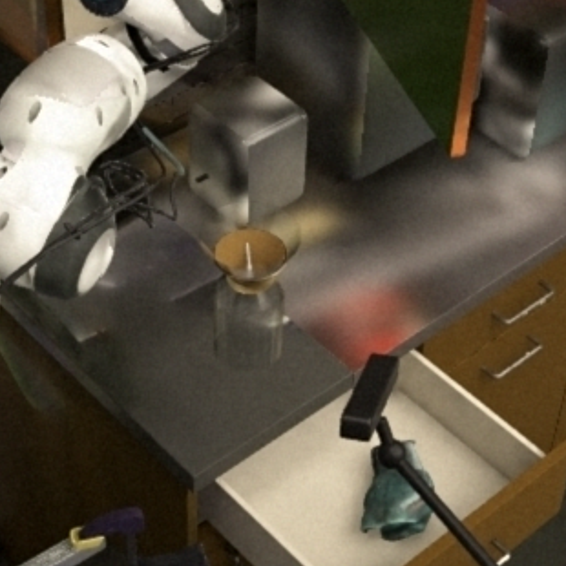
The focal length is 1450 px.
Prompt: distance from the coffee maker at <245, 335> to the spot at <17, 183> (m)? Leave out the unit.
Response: 0.79

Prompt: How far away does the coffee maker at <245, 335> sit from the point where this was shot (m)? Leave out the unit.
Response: 2.10

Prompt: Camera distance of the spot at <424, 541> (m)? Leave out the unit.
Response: 2.16

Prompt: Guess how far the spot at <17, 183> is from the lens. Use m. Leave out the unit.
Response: 1.35

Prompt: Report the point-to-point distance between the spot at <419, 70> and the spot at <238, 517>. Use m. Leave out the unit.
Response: 0.72

